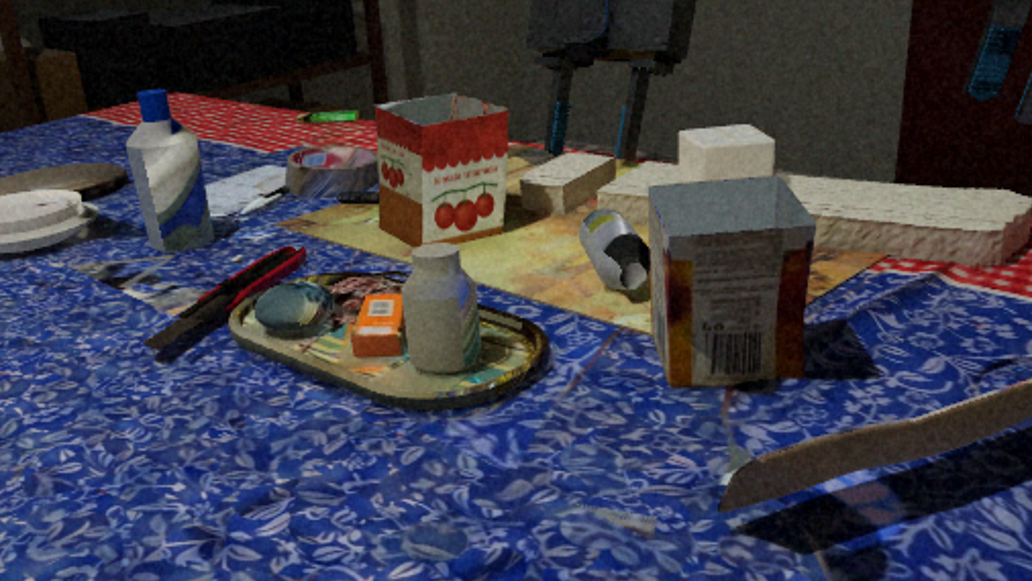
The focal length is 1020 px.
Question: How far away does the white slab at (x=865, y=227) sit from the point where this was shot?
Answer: about 726 mm

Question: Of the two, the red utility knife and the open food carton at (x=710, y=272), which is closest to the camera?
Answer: the open food carton

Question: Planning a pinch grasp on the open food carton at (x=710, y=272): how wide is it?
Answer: about 90 mm

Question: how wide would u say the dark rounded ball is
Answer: about 52 mm

